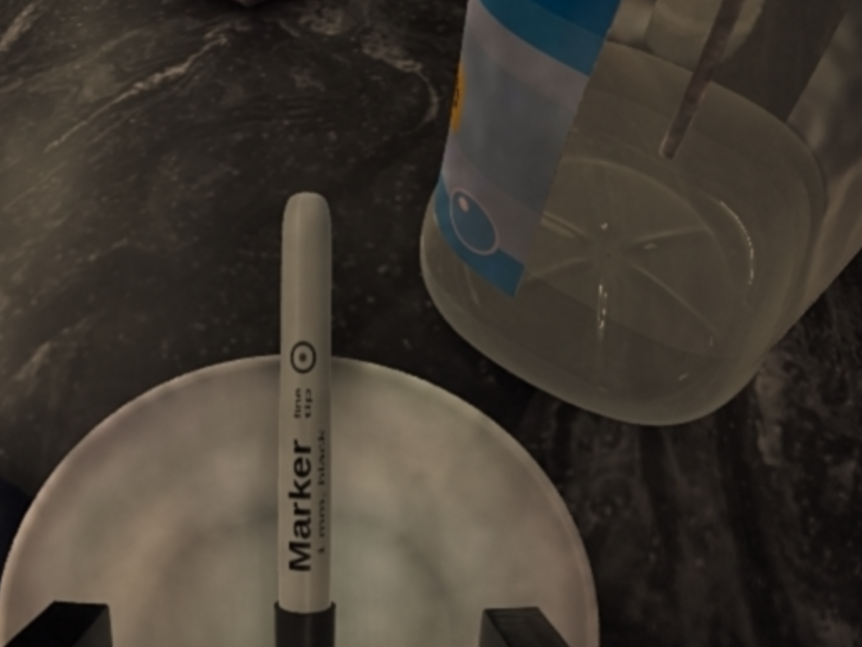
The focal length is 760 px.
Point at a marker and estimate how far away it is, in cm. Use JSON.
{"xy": [313, 592], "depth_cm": 14.1}
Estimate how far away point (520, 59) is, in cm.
13.6
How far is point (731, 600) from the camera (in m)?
0.169
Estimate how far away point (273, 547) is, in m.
0.180
